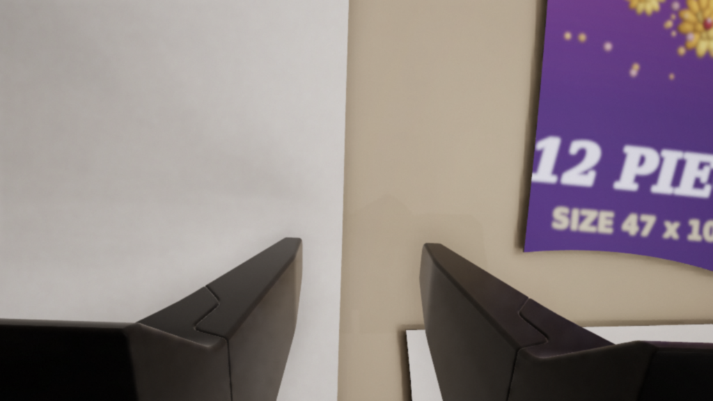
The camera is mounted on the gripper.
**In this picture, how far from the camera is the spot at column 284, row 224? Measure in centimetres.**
13.3cm, roughly.

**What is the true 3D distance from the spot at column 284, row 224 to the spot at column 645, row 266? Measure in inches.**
That's roughly 4.5in.

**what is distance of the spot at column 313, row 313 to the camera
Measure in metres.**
Close to 0.135m.

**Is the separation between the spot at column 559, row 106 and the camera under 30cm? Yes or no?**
Yes

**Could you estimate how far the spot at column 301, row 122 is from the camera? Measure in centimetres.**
Its depth is about 13.3cm.

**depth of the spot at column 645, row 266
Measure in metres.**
Somewhere near 0.150m.

